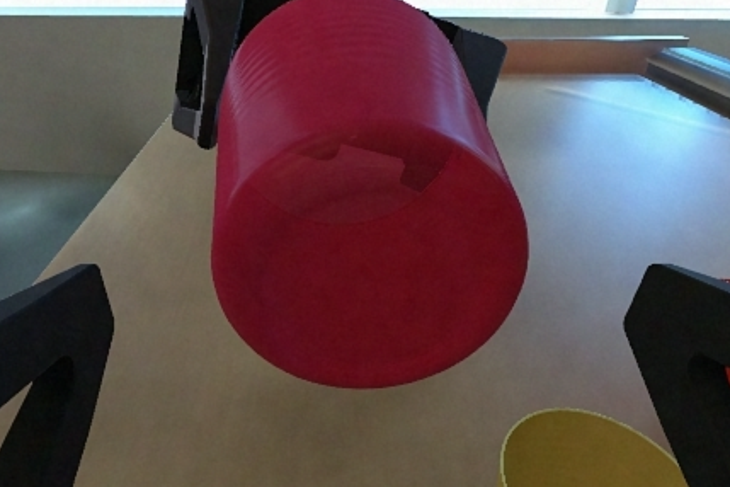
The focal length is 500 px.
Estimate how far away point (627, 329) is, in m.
0.09
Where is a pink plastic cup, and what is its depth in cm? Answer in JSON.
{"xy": [349, 179], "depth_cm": 7.4}
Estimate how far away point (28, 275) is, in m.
1.68
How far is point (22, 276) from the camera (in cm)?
167.4
